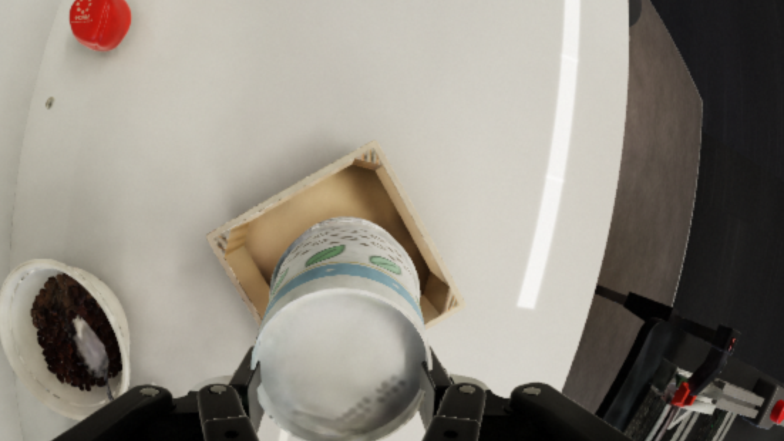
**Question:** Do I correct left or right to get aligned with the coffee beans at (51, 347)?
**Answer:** Left

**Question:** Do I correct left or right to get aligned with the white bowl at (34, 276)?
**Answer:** Left

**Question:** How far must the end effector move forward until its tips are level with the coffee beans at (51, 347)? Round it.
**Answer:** Roughly 15 centimetres

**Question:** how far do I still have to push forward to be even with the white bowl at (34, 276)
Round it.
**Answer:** Roughly 14 centimetres

